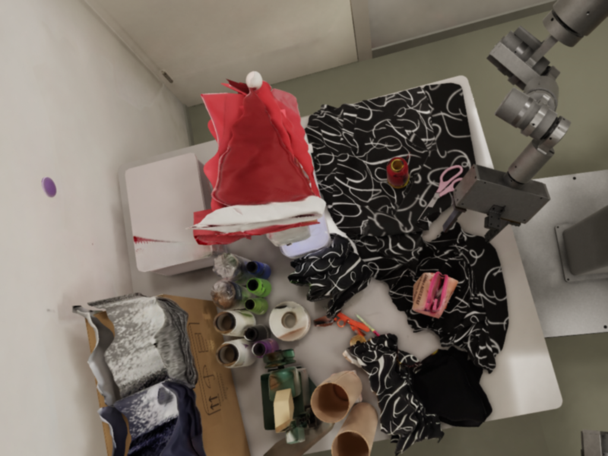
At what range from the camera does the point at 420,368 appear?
4.309ft

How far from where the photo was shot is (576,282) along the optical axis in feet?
5.482

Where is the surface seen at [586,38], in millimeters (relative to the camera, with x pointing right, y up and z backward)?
(1195, 801, -2225)

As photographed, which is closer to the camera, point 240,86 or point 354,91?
point 240,86

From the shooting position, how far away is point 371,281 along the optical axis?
1391 millimetres

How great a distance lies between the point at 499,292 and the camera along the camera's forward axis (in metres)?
1.322

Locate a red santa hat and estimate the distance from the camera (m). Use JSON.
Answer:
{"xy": [257, 184], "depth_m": 1.158}

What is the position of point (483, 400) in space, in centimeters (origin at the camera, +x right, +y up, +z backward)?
(43.4, -41.8, -127.6)

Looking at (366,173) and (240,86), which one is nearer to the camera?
(240,86)

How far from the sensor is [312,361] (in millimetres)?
1378

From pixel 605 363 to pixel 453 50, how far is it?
1414 millimetres

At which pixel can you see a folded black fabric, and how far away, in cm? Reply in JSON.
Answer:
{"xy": [452, 394], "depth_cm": 126.6}

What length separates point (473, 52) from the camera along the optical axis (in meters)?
2.297

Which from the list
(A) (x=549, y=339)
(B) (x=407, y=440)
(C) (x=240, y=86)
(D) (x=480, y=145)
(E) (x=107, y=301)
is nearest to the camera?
(E) (x=107, y=301)

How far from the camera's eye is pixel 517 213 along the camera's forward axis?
1.084 m

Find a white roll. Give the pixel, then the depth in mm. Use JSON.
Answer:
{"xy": [296, 319], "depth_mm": 1355}

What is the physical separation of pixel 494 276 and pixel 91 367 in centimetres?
96.0

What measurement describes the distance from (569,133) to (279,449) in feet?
5.685

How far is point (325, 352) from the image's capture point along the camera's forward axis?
137.6 centimetres

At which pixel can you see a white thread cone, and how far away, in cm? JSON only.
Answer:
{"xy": [235, 323], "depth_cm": 125.7}

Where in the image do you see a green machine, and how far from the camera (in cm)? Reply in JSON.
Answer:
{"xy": [301, 433], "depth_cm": 115.5}

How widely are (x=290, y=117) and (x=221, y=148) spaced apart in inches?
8.43

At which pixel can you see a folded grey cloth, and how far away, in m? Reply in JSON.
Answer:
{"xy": [149, 337], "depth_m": 1.042}
